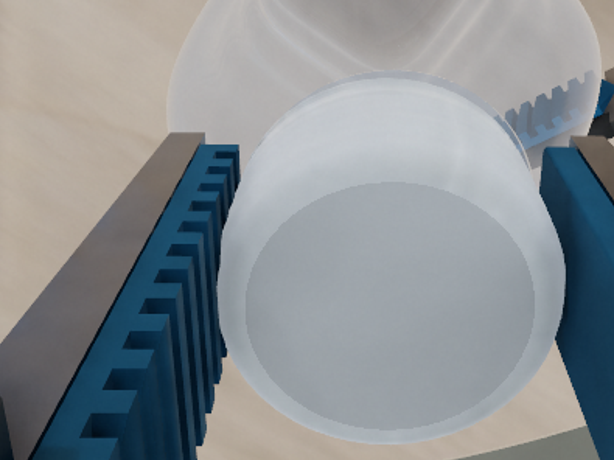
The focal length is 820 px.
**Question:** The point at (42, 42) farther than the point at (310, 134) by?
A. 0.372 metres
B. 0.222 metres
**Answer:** B

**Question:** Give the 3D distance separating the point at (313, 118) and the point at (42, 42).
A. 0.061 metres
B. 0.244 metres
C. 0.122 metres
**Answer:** B

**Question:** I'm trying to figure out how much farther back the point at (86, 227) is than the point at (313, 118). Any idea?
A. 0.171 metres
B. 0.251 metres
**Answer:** B

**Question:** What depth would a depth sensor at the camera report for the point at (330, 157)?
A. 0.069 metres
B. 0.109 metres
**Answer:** A

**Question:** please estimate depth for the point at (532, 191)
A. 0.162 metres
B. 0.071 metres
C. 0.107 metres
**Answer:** B

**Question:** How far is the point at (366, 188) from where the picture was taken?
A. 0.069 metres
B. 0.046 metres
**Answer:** A

